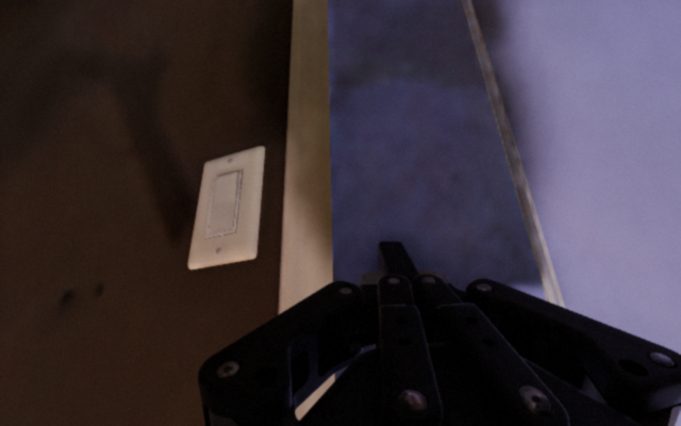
offset from gripper axis to point (451, 225): right by 3.3cm / up by 1.4cm
point (173, 275) vert. offset from the gripper's centerline, wrist cam: down by 8.3cm
point (173, 275) left or right of hand: left
